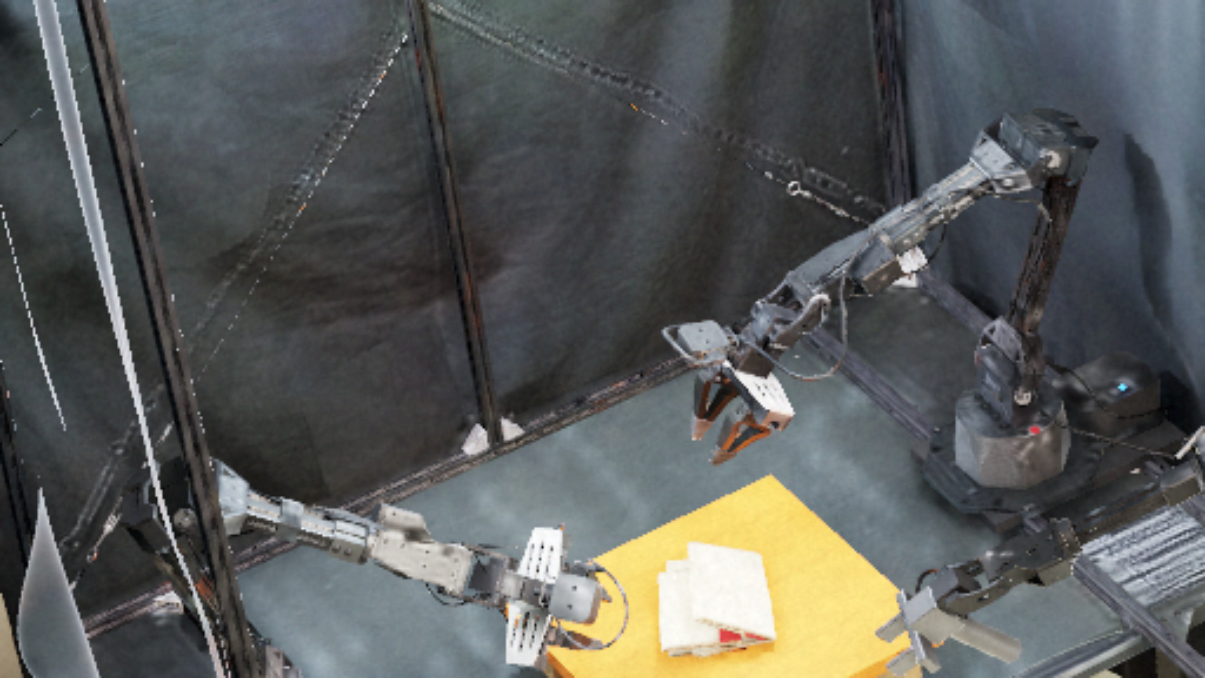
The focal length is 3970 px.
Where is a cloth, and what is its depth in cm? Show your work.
Location: (704, 589)
Edges: (659, 602), (767, 593)
Size in the image = √((767 − 659)² + (602 − 593)²) = 108 px
Actual size ≈ 12.0 cm
Depth = focal length × actual size / size in the image = 3970 × 12.0 / 108 = 441.1 cm
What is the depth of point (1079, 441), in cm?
466.8
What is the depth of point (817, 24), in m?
4.809
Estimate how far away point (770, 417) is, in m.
4.399
